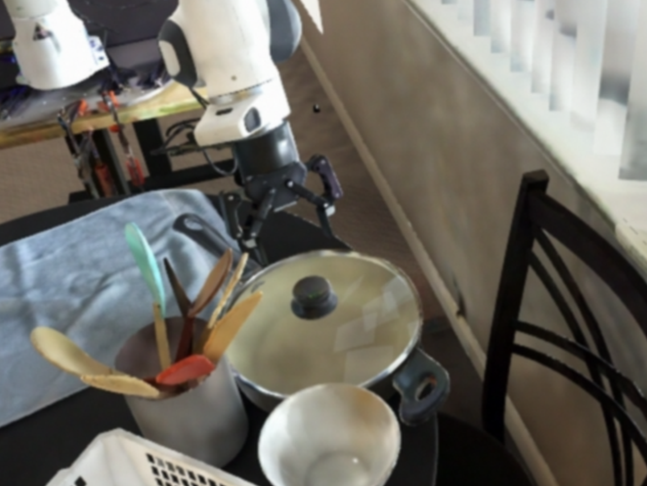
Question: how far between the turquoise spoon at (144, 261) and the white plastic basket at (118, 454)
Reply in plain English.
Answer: 225 millimetres or so.

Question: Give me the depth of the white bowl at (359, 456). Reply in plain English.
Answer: Somewhere near 905 millimetres.

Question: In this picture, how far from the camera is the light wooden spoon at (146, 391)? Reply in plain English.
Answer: Its depth is about 774 millimetres.

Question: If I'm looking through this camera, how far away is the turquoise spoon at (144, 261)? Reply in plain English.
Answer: Roughly 915 millimetres.

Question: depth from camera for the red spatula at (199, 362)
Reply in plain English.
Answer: It's about 792 millimetres away.

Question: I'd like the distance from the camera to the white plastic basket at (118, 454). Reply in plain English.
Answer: 874 millimetres, roughly.

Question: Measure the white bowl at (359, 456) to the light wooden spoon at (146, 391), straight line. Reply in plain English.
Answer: I get 278 millimetres.

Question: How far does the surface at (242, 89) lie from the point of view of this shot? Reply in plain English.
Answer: About 858 millimetres from the camera.

